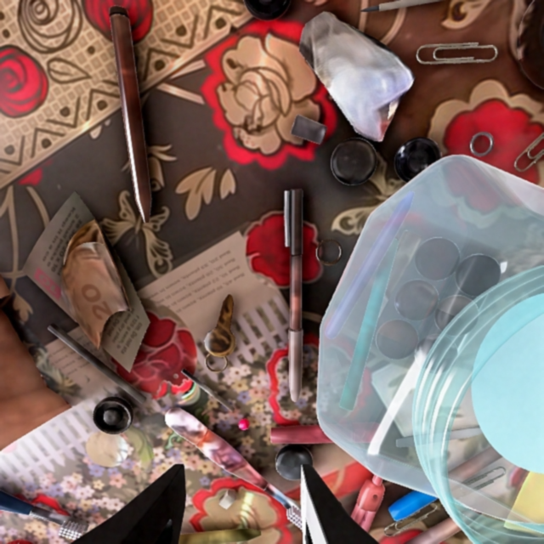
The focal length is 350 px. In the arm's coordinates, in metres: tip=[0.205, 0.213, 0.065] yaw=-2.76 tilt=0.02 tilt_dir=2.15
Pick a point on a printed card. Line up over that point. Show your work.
Printed card: pixel (122, 338)
Going straight down, the gripper lands at: (257, 333)
Error right in the image ≈ -0.086 m
Error up in the image ≈ -0.001 m
Image right, in the arm's axes = (cos(yaw), sin(yaw)) = (cos(-2.76), sin(-2.76)) = (-0.928, -0.372)
Image up, in the arm's axes = (-sin(yaw), cos(yaw)) = (0.372, -0.928)
Move = error right × image right + error up × image up = -0.086 × (-0.928, -0.372) + (-0.001) × (0.372, -0.928) = (0.079, 0.033) m
New position = tip + move = (0.205, 0.213) + (0.079, 0.033) = (0.284, 0.246) m
Distance to move = √(0.079² + 0.033²) = 0.086 m
Lined up to begin with (within 0.02 m)? 0.086 ≥ 0.02, so no
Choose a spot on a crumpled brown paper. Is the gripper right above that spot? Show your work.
Crumpled brown paper: pixel (103, 289)
Going straight down, the gripper lands at: (257, 333)
Error right in the image ≈ -0.092 m
Error up in the image ≈ 0.033 m
Image right, in the arm's axes = (cos(yaw), sin(yaw)) = (cos(-2.76), sin(-2.76)) = (-0.928, -0.372)
Image up, in the arm's axes = (-sin(yaw), cos(yaw)) = (0.372, -0.928)
Move = error right × image right + error up × image up = -0.092 × (-0.928, -0.372) + 0.033 × (0.372, -0.928) = (0.098, 0.004) m
New position = tip + move = (0.205, 0.213) + (0.098, 0.004) = (0.303, 0.217) m
Distance to move = √(0.098² + 0.004²) = 0.098 m
Lined up (within 0.02 m)? 0.098 ≥ 0.02, so no
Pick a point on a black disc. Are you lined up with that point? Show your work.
Black disc: pixel (284, 458)
Going straight down, the gripper lands at: (257, 333)
Error right in the image ≈ 0.018 m
Error up in the image ≈ -0.090 m
Image right, in the arm's axes = (cos(yaw), sin(yaw)) = (cos(-2.76), sin(-2.76)) = (-0.928, -0.372)
Image up, in the arm's axes = (-sin(yaw), cos(yaw)) = (0.372, -0.928)
Move = error right × image right + error up × image up = 0.018 × (-0.928, -0.372) + (-0.090) × (0.372, -0.928) = (-0.050, 0.077) m
New position = tip + move = (0.205, 0.213) + (-0.050, 0.077) = (0.155, 0.290) m
Distance to move = √((-0.050)² + 0.077²) = 0.092 m
Lined up (within 0.02 m)? 0.092 ≥ 0.02, so no
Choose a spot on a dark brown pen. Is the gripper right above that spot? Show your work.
Dark brown pen: pixel (127, 60)
Going straight down, the gripper lands at: (257, 333)
Error right in the image ≈ -0.066 m
Error up in the image ≈ 0.159 m
Image right, in the arm's axes = (cos(yaw), sin(yaw)) = (cos(-2.76), sin(-2.76)) = (-0.928, -0.372)
Image up, in the arm's axes = (-sin(yaw), cos(yaw)) = (0.372, -0.928)
Move = error right × image right + error up × image up = -0.066 × (-0.928, -0.372) + 0.159 × (0.372, -0.928) = (0.120, -0.123) m
New position = tip + move = (0.205, 0.213) + (0.120, -0.123) = (0.325, 0.090) m
Distance to move = √(0.120² + (-0.123)²) = 0.172 m
Lined up (within 0.02 m)? 0.172 ≥ 0.02, so no
